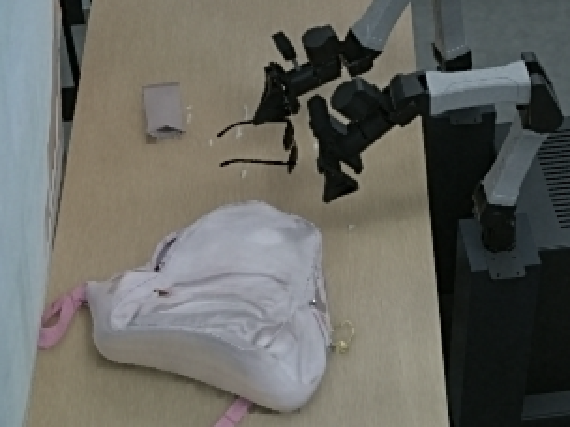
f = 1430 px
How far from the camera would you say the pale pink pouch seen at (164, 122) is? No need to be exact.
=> Around 308 cm.
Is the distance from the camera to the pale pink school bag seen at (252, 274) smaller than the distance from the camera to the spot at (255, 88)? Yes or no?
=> Yes.
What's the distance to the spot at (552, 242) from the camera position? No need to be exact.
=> Around 294 cm.
